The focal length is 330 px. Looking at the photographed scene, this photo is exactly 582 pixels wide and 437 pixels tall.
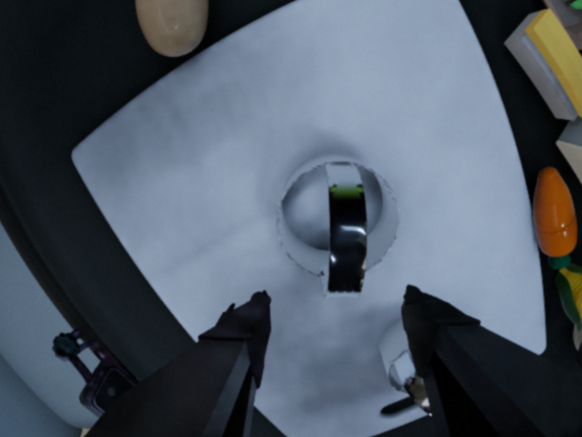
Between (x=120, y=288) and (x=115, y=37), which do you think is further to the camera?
(x=120, y=288)

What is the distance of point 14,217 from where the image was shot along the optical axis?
0.221 m

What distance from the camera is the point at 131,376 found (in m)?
0.271

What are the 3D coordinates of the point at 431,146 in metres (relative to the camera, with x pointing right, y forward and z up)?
(0.085, 0.186, 0.044)

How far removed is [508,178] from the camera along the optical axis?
190 mm

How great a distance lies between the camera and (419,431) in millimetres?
290

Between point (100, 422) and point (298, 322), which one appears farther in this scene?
point (298, 322)

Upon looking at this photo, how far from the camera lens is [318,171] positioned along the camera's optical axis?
7.61 inches

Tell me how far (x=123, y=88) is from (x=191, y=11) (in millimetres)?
77

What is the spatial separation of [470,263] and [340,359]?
0.402 feet

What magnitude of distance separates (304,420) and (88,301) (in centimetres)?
22.1

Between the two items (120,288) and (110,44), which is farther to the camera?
(120,288)

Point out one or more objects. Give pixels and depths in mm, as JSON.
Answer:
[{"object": "cookie cutter", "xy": [345, 203], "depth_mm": 127}, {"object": "orange toy vegetable", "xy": [558, 224], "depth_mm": 174}, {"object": "yellow grey block", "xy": [555, 92], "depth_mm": 159}]

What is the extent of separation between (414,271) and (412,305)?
130mm

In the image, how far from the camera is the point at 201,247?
0.694 feet

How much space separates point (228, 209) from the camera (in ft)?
0.665

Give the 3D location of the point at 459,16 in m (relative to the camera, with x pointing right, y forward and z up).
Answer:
(0.102, 0.158, 0.124)

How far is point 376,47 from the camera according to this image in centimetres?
16.8
